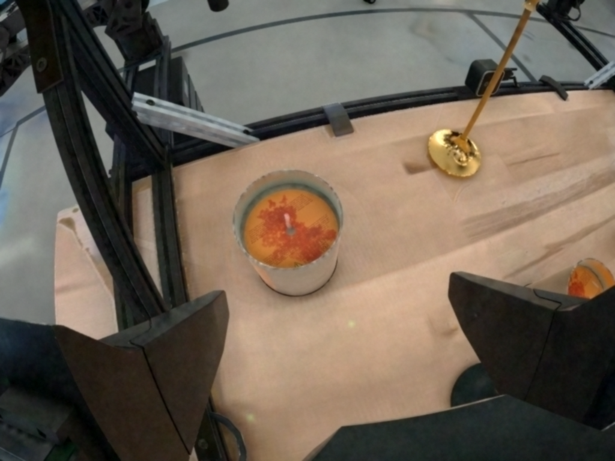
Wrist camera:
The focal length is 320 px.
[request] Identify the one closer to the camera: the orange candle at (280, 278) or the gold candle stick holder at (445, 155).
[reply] The orange candle
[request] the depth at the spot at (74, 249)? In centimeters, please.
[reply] 31 cm
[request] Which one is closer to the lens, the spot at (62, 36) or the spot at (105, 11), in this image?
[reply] The spot at (62, 36)
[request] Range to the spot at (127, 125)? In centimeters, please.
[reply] 24 cm
